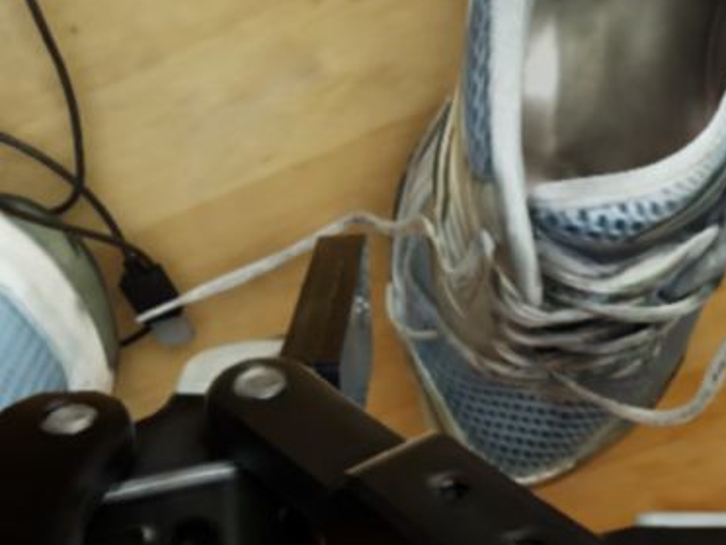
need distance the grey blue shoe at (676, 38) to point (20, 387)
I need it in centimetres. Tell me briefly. I'd say 21.4 cm.
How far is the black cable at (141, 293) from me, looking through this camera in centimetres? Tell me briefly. Looks like 37.6 cm.
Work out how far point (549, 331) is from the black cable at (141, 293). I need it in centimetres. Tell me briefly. Close to 15.2 cm.
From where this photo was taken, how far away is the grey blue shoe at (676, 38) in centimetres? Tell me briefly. The depth is 29.0 cm.
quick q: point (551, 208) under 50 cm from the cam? yes
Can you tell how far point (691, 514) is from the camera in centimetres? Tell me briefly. I'd estimate 9.7 cm.
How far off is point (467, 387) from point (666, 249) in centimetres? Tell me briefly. It comes to 10.5 cm.
